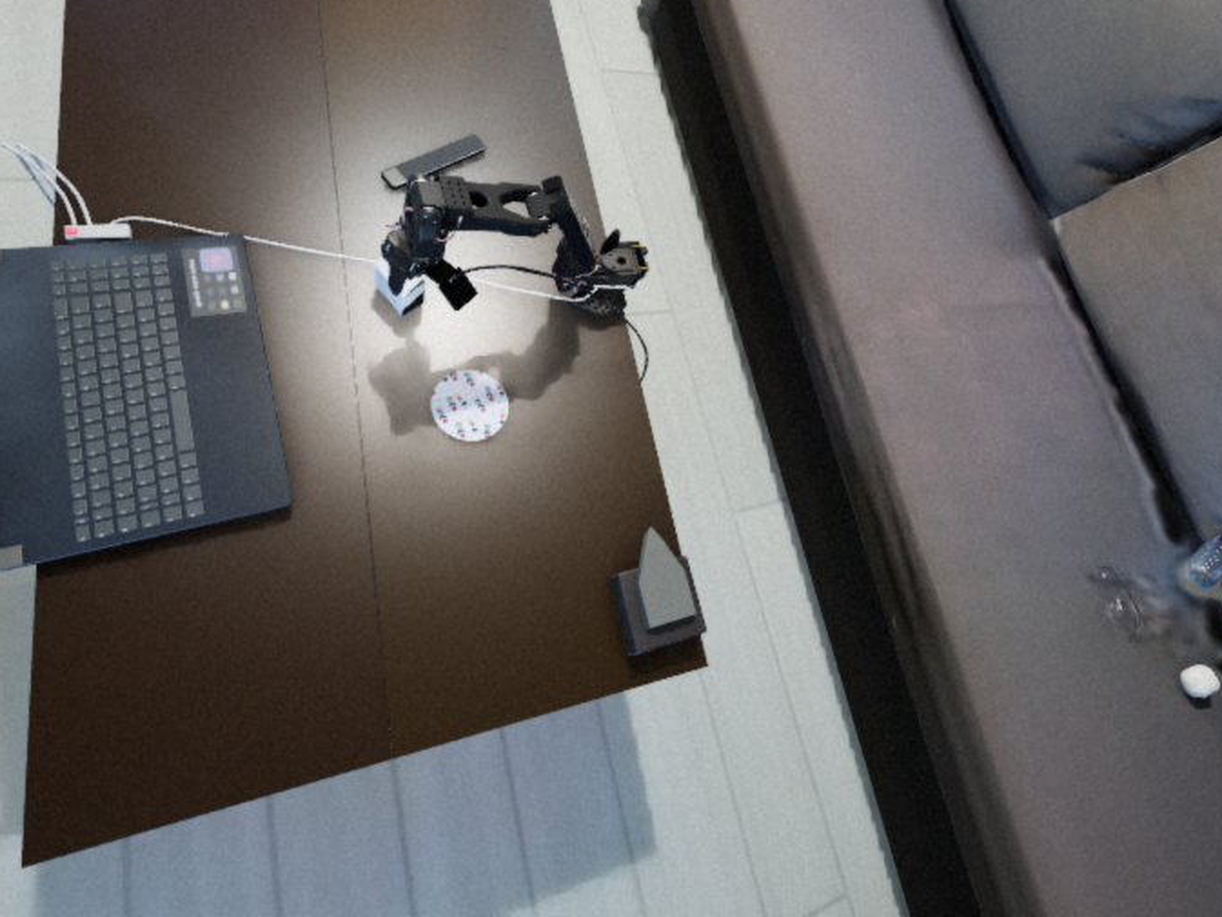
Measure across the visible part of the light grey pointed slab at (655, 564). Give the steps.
Actual span: about 11.5 cm
Edge pixels: (646, 530), (671, 620)
Apparent span = sqrt((671 - 646)^2 + (620 - 530)^2) = 93 px
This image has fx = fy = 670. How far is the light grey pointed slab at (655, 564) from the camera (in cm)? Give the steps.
Distance from the camera = focal length * actual span / apparent span = 670 * 11.5 / 93 = 82.8 cm
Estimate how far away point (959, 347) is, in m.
1.257
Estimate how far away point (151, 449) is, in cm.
72.7
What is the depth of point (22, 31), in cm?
126.0
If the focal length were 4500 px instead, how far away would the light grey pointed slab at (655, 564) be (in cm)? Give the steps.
Distance from the camera = focal length * actual span / apparent span = 4500 * 11.5 / 93 = 556.5 cm
